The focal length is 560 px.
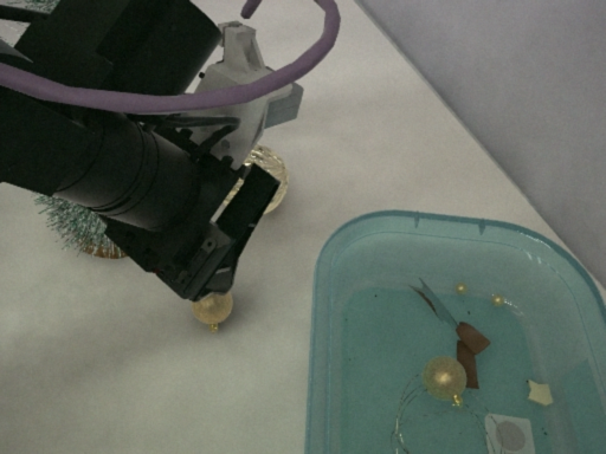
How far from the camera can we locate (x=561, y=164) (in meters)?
0.659

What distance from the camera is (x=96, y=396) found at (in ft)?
1.558

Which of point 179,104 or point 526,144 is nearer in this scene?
point 179,104

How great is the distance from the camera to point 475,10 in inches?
29.08

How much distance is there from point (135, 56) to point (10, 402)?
0.344 metres

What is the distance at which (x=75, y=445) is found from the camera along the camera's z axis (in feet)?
1.469

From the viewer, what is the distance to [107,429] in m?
0.458

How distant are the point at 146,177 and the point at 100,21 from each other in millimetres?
86

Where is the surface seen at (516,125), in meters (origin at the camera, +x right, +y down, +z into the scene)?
(0.275, -0.130, 0.714)

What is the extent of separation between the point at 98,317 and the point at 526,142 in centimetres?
54.4

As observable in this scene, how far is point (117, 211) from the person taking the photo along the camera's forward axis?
312mm

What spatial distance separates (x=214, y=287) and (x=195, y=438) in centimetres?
13.4

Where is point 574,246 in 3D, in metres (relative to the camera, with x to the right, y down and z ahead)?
(0.326, 0.023, 0.668)

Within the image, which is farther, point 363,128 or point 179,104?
point 363,128

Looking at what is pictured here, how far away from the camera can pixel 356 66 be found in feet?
2.755

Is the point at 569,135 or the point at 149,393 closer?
the point at 149,393

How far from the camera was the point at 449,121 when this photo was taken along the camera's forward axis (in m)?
0.775
